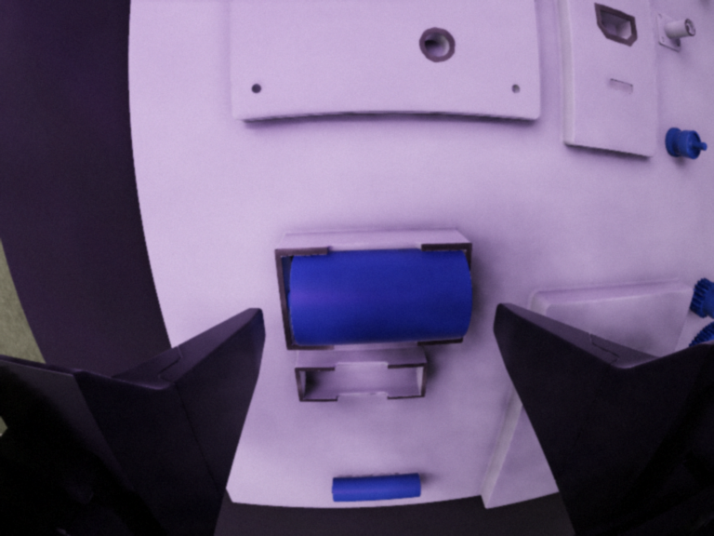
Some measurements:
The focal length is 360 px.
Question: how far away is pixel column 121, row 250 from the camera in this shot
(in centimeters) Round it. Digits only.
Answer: 14

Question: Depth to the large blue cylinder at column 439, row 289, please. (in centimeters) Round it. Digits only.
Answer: 11

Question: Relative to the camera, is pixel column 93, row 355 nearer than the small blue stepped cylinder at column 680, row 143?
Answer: no

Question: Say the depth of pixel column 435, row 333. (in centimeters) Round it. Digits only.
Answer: 11

